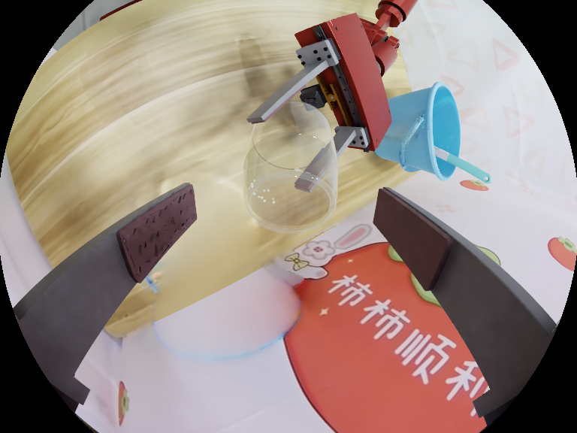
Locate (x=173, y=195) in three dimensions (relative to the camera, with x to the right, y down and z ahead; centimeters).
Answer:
(-4.9, -0.9, 7.5)

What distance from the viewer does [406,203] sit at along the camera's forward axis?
0.07m

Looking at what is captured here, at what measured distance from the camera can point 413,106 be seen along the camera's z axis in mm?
274

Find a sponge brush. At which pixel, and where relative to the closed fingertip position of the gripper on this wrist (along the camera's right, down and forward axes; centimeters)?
(444, 153), offset (34.6, -13.2, 23.7)

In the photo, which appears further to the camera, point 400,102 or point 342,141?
point 400,102

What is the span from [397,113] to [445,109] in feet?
0.53

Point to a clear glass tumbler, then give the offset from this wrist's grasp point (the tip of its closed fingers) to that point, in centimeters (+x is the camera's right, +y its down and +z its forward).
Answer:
(294, 142), offset (0.5, -3.6, 1.3)

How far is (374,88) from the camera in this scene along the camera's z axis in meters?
0.19

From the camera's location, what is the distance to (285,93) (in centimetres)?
13.0

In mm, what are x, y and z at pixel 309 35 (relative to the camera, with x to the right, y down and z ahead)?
(20, -174, 137)

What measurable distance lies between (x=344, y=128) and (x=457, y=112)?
0.36m

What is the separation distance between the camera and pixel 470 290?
0.03 m

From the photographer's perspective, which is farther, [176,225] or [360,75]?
[360,75]

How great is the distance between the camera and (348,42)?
0.14 meters

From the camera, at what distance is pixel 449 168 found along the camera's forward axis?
34.1 cm

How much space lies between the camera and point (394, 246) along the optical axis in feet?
0.25

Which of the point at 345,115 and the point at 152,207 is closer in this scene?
the point at 152,207
